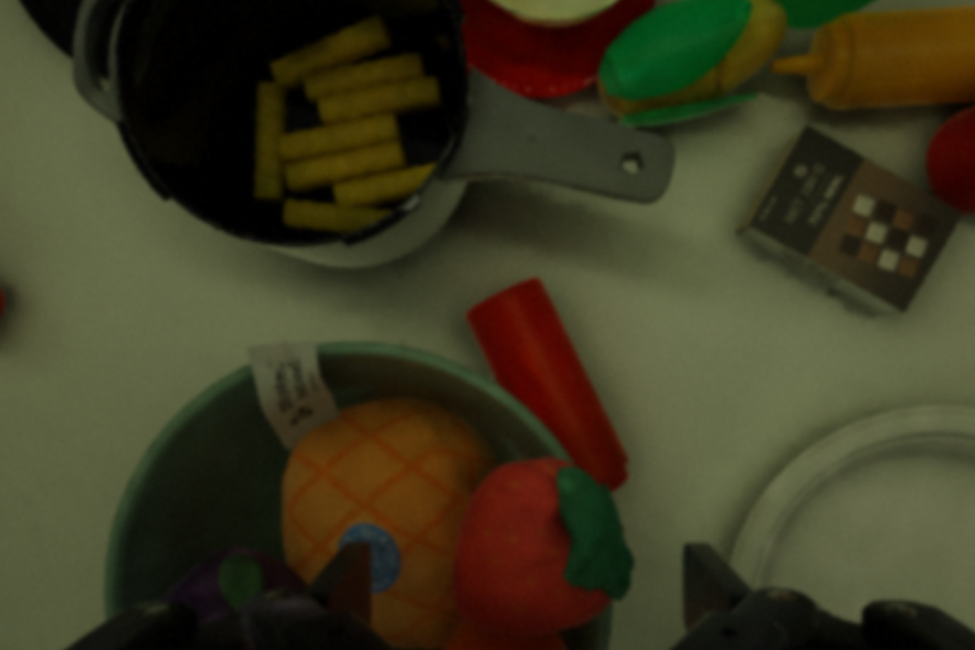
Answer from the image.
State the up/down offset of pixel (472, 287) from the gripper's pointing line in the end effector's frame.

Up 8.6 centimetres.

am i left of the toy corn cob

Yes.

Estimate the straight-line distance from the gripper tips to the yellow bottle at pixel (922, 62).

Around 24.5 centimetres.

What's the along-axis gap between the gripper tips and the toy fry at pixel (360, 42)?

Around 11.2 centimetres.

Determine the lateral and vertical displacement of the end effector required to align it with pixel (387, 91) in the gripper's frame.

Left 5.9 centimetres; up 16.8 centimetres.

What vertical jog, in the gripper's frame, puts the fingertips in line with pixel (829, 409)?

Up 3.1 centimetres.

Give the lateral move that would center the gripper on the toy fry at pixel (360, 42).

Left 6.9 centimetres.

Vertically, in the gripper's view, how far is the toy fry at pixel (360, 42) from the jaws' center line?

Up 18.7 centimetres.

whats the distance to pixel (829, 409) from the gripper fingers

Around 18.8 centimetres.

